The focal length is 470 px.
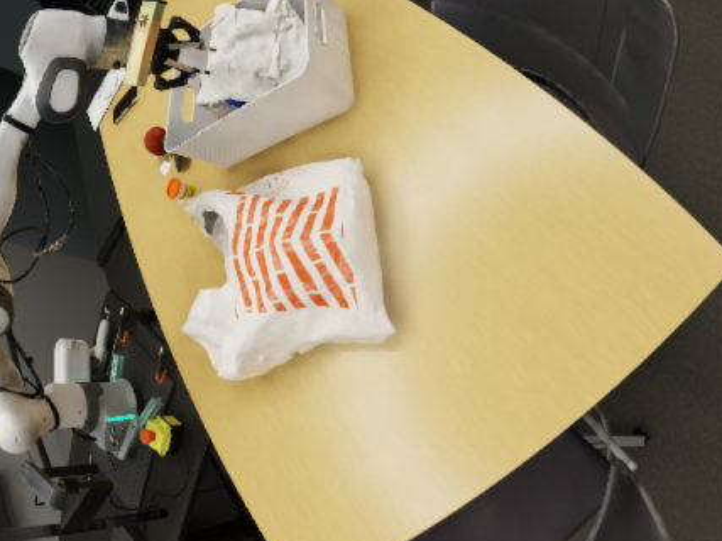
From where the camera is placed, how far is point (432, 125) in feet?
2.407

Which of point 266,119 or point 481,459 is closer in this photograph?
point 481,459

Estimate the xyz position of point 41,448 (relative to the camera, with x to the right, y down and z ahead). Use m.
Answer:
(-0.953, 0.531, 1.103)

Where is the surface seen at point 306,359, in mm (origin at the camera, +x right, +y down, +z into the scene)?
(-95, 154, 804)

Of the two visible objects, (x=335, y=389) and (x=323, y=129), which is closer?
(x=335, y=389)

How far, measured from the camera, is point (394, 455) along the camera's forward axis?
0.686 metres

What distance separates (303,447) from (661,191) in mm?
698

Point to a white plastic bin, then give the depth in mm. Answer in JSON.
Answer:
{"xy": [313, 88], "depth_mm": 742}

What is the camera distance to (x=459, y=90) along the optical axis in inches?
28.16

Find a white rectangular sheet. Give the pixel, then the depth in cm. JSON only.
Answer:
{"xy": [100, 100], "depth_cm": 153.2}

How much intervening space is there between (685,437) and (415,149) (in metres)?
1.291

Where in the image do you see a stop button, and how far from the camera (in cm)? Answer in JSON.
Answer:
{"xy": [164, 426], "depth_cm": 99.2}

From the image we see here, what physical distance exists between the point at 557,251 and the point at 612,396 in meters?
1.044

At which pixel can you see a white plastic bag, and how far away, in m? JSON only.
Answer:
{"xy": [317, 264], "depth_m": 0.679}

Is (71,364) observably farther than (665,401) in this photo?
No

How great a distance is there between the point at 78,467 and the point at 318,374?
0.976m

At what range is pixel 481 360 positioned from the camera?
0.636 metres

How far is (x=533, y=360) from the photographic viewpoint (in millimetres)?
595

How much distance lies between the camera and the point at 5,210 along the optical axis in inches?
24.60

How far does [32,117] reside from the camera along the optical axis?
0.669m

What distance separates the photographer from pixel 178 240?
3.502 ft
